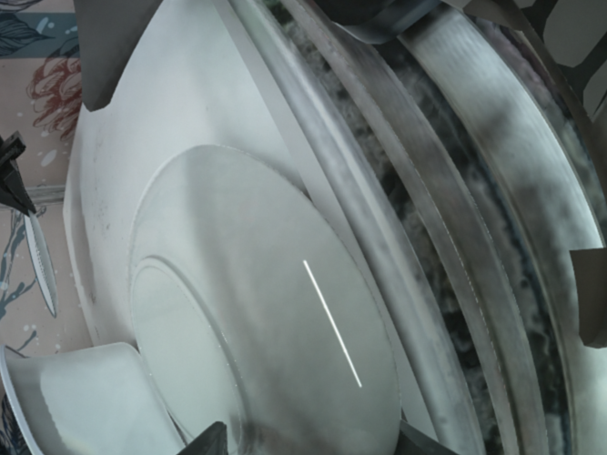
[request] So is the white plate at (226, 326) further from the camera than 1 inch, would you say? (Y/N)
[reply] Y.
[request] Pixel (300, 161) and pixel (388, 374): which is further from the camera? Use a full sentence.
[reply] Between pixel (300, 161) and pixel (388, 374), the more distant from the lens is pixel (300, 161).
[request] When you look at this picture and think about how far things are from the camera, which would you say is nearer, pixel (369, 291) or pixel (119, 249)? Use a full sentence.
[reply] From the camera's viewpoint, the closer of pixel (369, 291) and pixel (119, 249) is pixel (369, 291).
